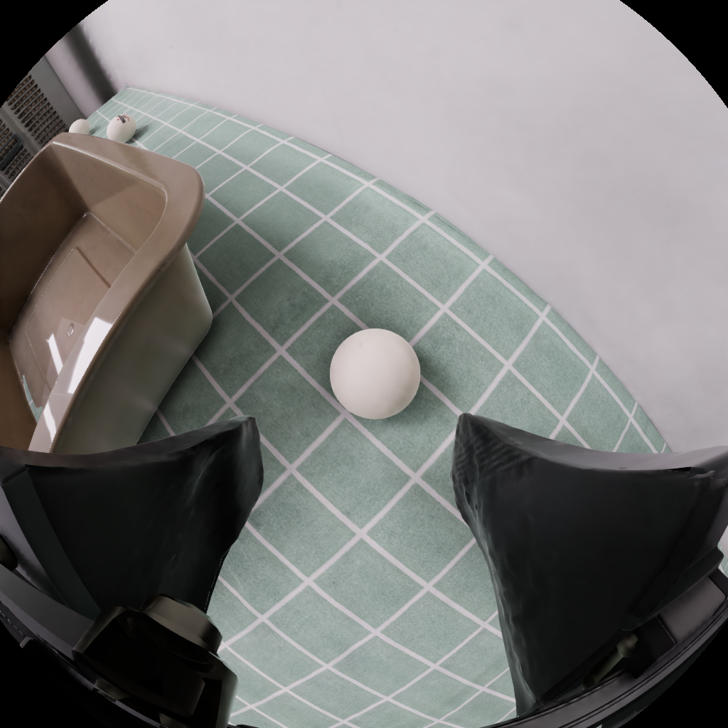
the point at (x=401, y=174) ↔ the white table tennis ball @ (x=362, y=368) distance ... 144 mm.
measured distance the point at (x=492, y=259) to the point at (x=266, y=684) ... 305 mm.
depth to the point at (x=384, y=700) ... 105 mm.
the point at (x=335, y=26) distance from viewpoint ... 94 mm.
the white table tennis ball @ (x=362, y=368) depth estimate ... 117 mm.
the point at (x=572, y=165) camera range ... 91 mm.
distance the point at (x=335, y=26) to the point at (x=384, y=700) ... 393 mm.
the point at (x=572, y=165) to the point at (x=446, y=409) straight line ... 134 mm.
